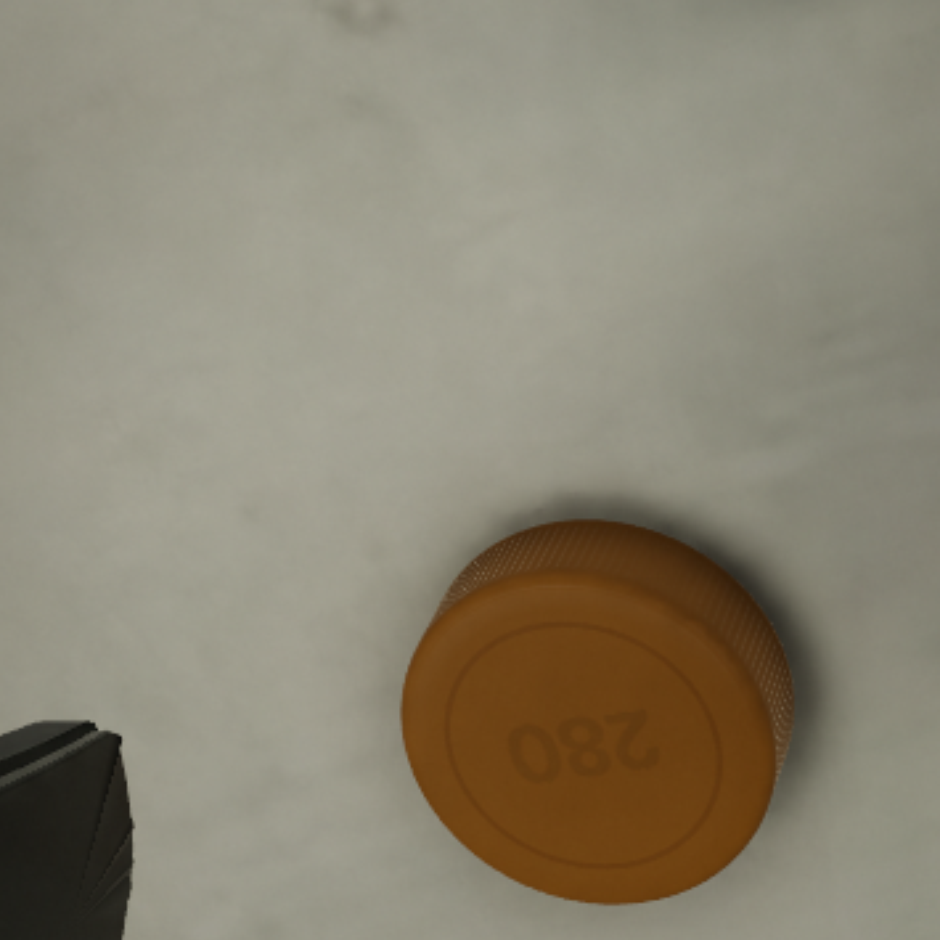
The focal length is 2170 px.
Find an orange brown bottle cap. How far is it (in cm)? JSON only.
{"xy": [605, 769], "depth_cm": 22.0}
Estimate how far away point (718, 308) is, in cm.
21.2
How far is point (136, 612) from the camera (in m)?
0.239
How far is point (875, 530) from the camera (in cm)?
21.7
